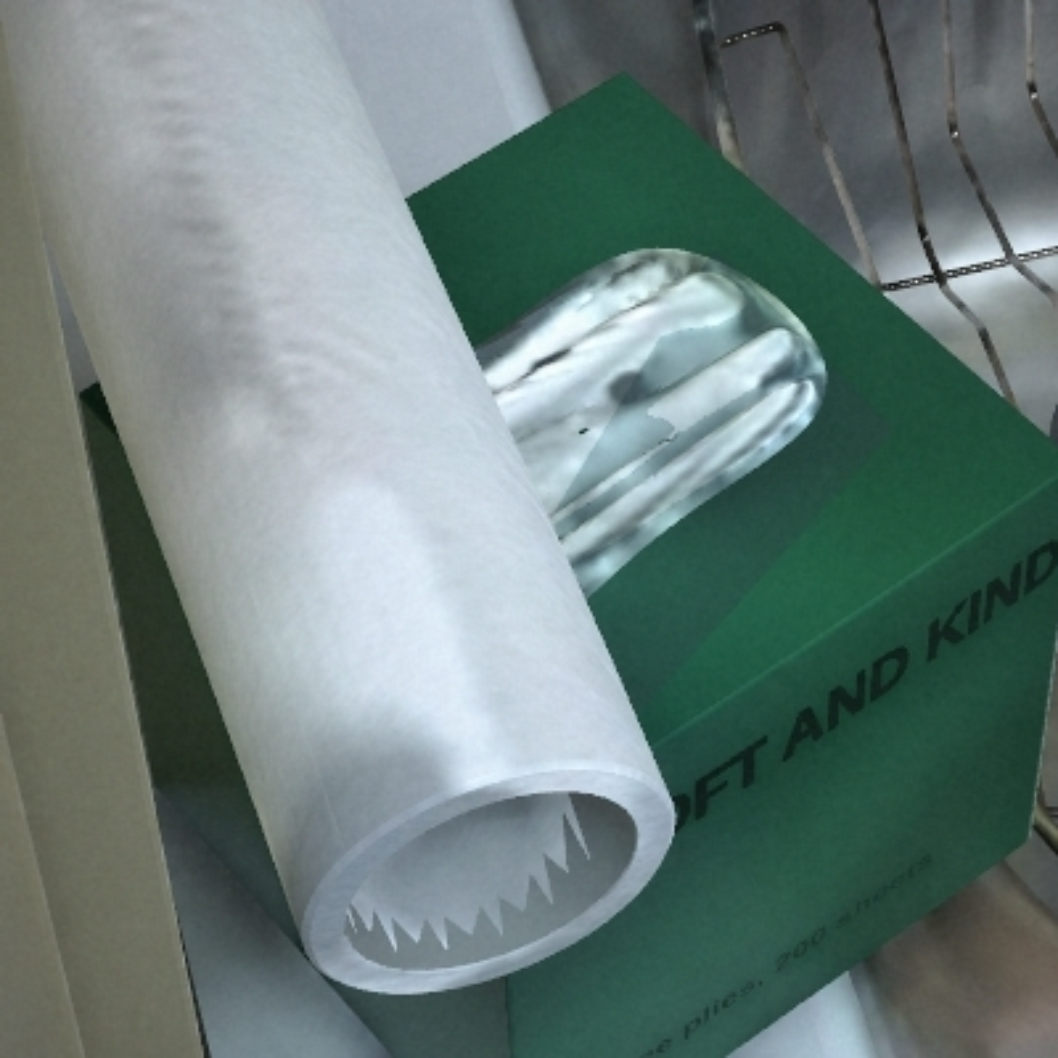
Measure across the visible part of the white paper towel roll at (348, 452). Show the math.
True span ~ 5.6 cm
Endpoints: (153, 524), (494, 400)
Span in the image = sqrt((494 - 153)**2 + (524 - 400)**2) = 363 px
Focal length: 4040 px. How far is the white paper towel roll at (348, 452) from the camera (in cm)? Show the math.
Distance = focal length * true span / span in the image = 4040 * 5.6 / 363 = 62.3 cm
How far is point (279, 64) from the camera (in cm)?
66.2
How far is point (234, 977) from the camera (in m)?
0.76
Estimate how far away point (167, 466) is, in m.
0.62
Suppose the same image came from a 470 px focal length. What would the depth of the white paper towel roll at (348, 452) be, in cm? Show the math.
Distance = focal length * true span / span in the image = 470 * 5.6 / 363 = 7.3 cm
